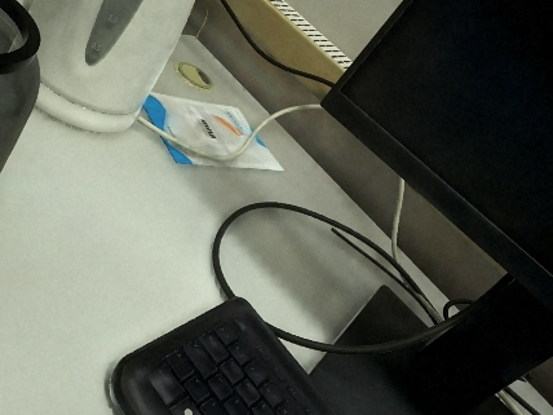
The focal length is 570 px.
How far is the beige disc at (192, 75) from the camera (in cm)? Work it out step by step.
Actual size ≈ 7.3 cm
Edge pixels: (174, 63), (214, 90)
Size in the image = sqrt((214 - 174)^2 + (90 - 63)^2) = 48 px
Distance from the camera = focal length * actual size / size in the image = 570 * 7.3 / 48 = 86.7 cm
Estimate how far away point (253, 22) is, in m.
0.891
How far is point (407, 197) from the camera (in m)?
0.835
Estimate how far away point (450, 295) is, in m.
0.811
